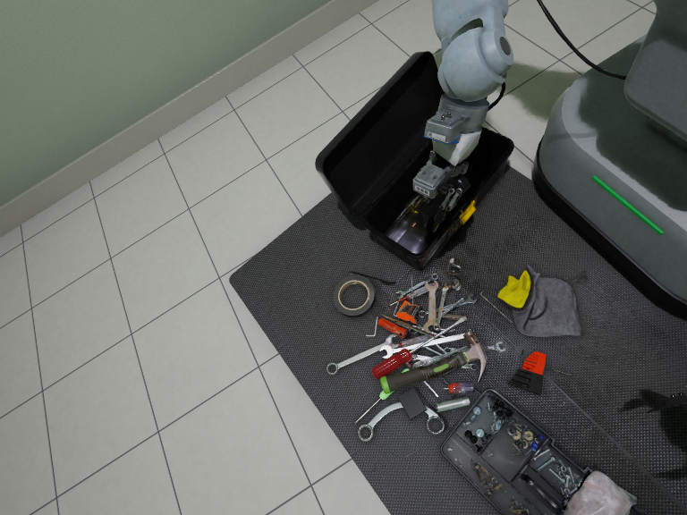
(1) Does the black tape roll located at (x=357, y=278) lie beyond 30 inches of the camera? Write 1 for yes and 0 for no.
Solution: 1
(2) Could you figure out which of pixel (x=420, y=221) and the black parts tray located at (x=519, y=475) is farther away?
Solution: pixel (x=420, y=221)
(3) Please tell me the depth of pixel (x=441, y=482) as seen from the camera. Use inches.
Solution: approx. 31.5 inches
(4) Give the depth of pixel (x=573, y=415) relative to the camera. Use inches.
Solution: approx. 31.2 inches
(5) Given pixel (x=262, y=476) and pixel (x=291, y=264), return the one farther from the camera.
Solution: pixel (x=291, y=264)
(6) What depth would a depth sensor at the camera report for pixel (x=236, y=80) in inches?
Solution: approx. 57.5 inches
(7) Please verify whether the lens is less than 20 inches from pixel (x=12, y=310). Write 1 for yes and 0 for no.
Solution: 0
